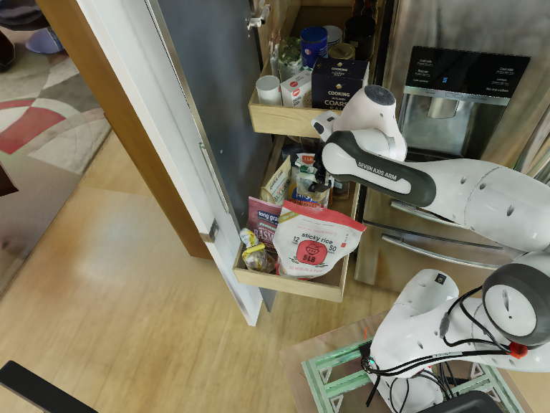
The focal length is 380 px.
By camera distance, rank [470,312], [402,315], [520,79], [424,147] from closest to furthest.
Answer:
[470,312]
[402,315]
[520,79]
[424,147]

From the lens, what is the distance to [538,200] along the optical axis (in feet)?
1.676

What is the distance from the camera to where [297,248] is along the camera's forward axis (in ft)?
3.446

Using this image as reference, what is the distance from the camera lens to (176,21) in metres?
0.707

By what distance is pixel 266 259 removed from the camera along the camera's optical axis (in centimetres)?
116.5

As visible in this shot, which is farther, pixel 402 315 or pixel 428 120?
pixel 428 120

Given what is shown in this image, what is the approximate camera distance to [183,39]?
74.0cm

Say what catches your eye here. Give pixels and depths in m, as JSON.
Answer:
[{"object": "blue canister", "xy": [314, 48], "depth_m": 1.022}, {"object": "white tub", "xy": [271, 83], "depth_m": 1.061}]

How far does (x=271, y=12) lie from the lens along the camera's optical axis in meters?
1.198

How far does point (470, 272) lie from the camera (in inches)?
63.81

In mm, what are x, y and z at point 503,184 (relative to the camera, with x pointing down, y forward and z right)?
(-31, 545, 326)

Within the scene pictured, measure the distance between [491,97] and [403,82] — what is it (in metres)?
0.210

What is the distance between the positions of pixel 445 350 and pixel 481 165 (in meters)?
0.337

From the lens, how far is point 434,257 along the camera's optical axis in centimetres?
150.6

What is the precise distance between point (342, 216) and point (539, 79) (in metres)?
0.537

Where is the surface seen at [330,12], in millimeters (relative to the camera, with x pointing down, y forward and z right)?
(-725, 1427, 208)

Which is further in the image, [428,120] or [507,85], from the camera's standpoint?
[428,120]

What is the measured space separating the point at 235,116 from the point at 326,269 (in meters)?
0.499
